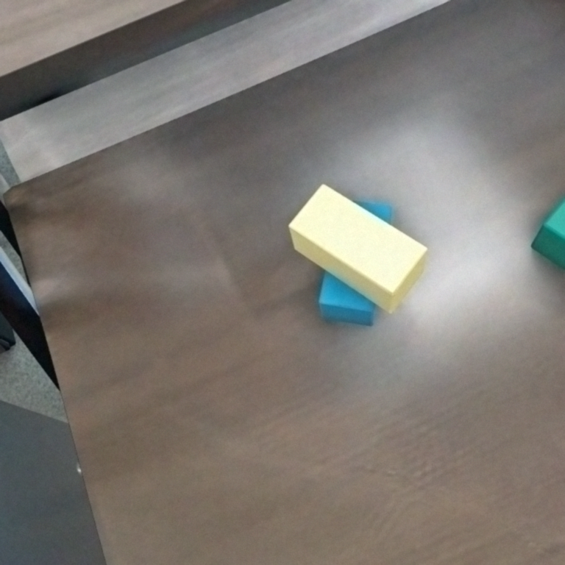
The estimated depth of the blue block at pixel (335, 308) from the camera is 0.323m.
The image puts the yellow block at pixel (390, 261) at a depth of 0.293m.
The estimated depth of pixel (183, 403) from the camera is 0.339m.
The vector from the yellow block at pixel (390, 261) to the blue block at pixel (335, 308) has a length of 0.044m.
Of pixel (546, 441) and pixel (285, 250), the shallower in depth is pixel (546, 441).
